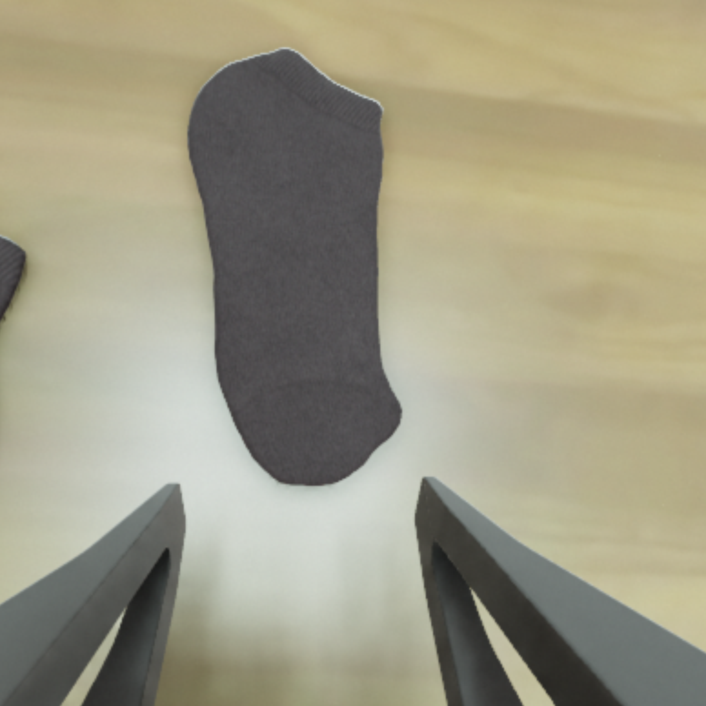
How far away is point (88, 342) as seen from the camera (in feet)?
0.580

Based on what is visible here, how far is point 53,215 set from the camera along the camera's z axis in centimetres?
19.3

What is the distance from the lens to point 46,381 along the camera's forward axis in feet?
0.553

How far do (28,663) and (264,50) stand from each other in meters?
0.264

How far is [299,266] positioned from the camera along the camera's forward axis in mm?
201

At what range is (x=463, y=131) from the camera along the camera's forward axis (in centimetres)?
25.0

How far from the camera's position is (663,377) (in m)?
0.221

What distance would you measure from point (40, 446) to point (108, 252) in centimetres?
8.1

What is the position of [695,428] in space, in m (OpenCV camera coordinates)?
(0.143, 0.036, 0.215)

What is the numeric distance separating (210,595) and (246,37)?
249 millimetres

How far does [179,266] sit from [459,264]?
0.394 ft

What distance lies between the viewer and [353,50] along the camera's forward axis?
0.255 m

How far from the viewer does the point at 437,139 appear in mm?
245

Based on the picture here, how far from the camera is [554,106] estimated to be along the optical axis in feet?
0.874

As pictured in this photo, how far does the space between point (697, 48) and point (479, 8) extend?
4.86 inches

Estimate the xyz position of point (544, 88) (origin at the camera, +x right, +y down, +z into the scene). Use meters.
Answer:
(0.092, -0.128, 0.270)

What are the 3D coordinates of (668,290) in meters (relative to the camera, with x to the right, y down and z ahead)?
(0.141, -0.025, 0.239)
